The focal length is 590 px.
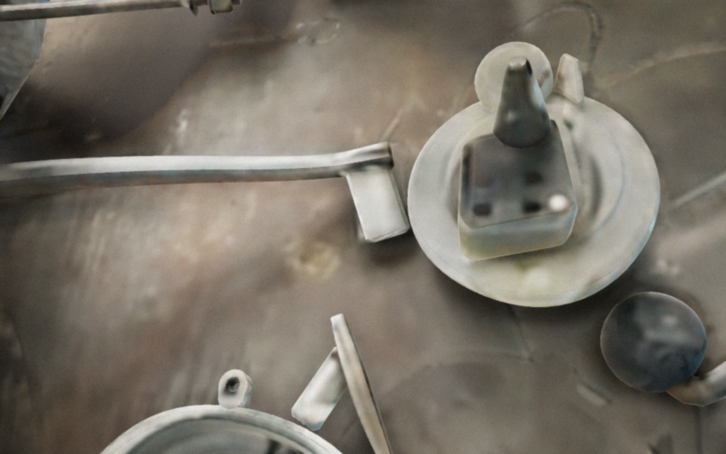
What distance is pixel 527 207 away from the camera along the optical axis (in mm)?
208

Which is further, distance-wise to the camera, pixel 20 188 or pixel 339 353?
pixel 20 188

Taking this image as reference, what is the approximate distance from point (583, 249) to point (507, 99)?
0.221 ft

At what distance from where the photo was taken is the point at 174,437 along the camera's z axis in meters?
0.24

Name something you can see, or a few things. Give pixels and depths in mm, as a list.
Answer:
- dark grey ball (667, 352): 221 mm

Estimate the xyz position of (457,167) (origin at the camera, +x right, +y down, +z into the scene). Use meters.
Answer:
(0.041, -0.026, 0.255)

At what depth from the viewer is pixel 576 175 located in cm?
24.3

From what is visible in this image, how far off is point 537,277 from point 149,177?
189 millimetres

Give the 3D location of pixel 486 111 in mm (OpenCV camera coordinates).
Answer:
(57, -54, 273)

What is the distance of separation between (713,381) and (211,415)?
0.635 ft

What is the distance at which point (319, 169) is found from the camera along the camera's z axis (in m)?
0.29

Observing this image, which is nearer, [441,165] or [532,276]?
[532,276]

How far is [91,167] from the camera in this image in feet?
0.95

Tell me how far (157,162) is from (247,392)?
125 mm

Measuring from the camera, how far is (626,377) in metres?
0.23

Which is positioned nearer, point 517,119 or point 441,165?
point 517,119

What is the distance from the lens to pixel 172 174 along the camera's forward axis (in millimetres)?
292

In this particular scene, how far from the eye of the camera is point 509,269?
0.764 feet
